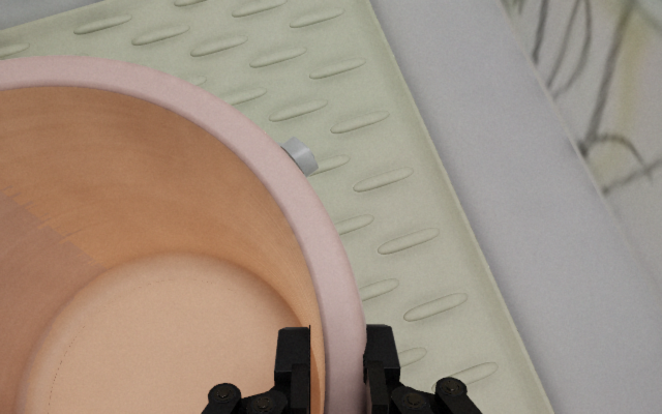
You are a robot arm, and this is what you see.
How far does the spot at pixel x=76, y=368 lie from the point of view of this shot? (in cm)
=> 31.5
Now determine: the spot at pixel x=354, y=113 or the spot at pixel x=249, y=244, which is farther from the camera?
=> spot at pixel x=354, y=113
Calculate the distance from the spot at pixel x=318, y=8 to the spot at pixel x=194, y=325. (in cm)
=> 22.0
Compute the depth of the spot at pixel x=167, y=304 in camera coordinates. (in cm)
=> 32.3
